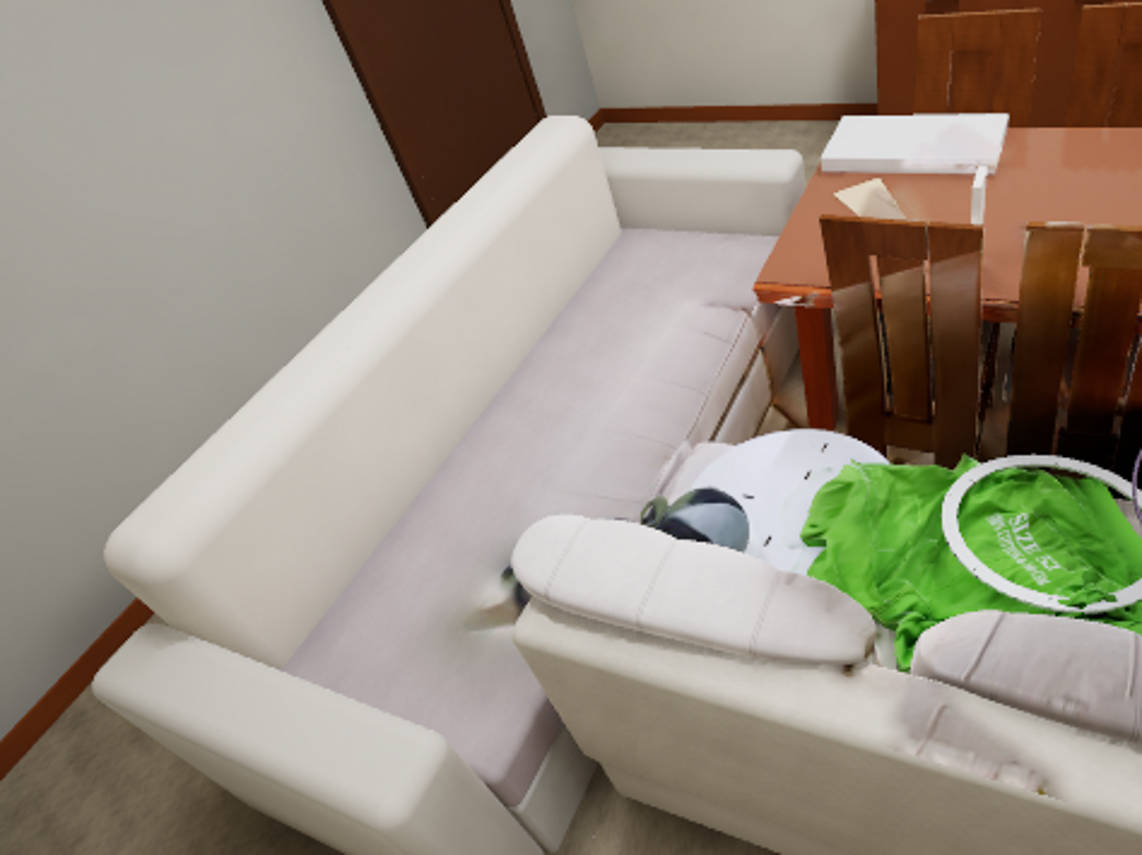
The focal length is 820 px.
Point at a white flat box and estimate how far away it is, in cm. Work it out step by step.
Position in the image: (940, 152)
Opposite edges: (829, 143), (1004, 143)
Span in the image = 1004 - 829 = 175 px
Real span ~ 46.2 cm
Depth = focal length * real span / span in the image = 820 * 46.2 / 175 = 216.5 cm
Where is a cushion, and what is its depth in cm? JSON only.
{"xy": [1116, 675], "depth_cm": 103.4}
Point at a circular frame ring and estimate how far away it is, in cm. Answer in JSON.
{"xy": [957, 547], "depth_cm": 152.8}
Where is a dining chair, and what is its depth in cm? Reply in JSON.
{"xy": [890, 340], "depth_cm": 193.9}
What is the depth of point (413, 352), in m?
1.986
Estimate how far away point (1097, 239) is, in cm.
151.8
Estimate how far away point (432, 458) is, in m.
2.106
